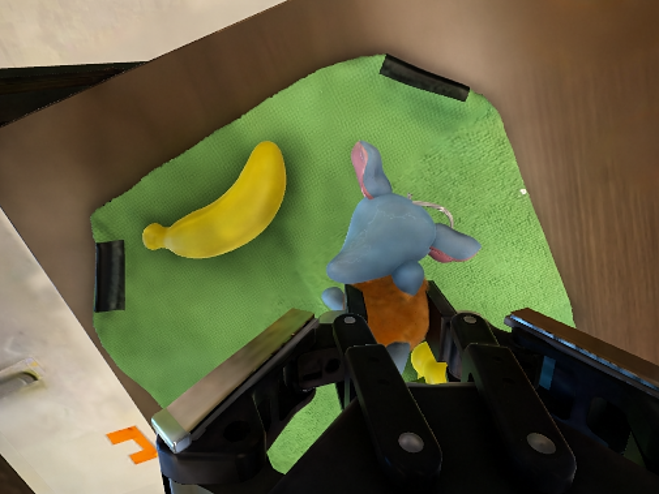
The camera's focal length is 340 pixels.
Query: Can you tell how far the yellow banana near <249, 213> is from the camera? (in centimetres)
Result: I'd say 18.1 cm.
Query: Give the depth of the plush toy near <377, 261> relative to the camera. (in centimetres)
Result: Estimated at 13.6 cm.
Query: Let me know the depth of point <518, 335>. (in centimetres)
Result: 11.4 cm from the camera.
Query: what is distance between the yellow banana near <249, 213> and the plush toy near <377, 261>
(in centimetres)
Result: It comes to 8.0 cm.
